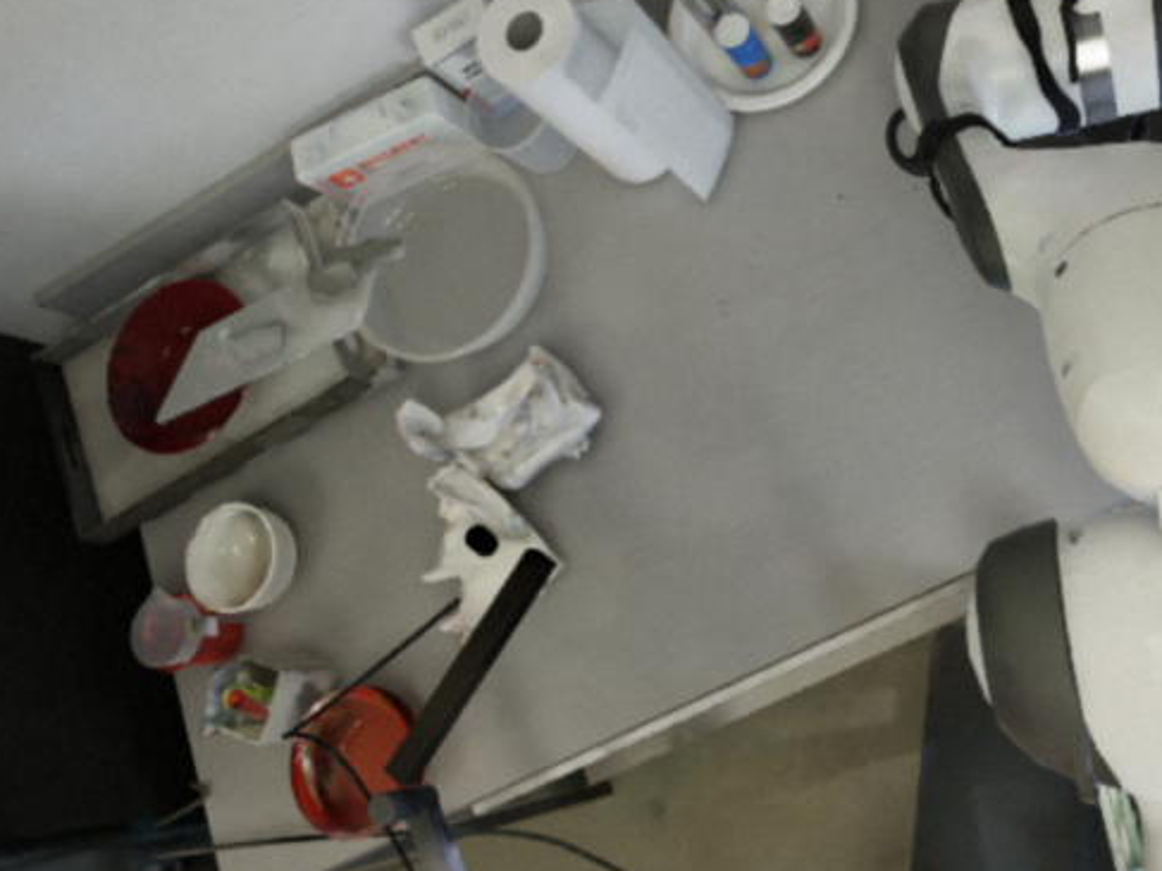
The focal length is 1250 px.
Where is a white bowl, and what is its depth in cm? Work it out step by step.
Position in the image: (232, 573)
Endpoints: (186, 558), (295, 558)
Apparent span = 295 − 186 = 109 px
Actual span ≈ 13.5 cm
Distance from the camera = focal length × actual span ÷ apparent span = 1250 × 13.5 ÷ 109 = 154.8 cm
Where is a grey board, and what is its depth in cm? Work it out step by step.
Position in the image: (275, 318)
Endpoints: (164, 400), (405, 252)
Apparent span = √((405 − 164)² + (400 − 252)²) = 283 px
Actual span ≈ 34.8 cm
Distance from the camera = focal length × actual span ÷ apparent span = 1250 × 34.8 ÷ 283 = 153.7 cm
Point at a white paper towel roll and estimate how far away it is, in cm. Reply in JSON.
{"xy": [621, 87], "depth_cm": 120.1}
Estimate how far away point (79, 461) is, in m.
1.55
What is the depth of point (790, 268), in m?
1.38
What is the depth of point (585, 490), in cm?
140.2
